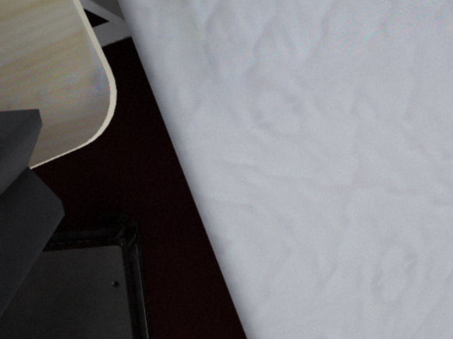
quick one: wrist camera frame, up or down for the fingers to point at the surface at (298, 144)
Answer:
down
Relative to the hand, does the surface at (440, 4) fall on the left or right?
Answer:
right
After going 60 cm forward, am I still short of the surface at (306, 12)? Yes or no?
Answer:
no
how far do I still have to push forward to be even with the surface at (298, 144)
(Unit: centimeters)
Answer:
about 35.8 cm
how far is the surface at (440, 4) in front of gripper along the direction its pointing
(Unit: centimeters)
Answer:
about 39.4 cm
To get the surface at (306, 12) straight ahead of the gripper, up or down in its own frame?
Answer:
down
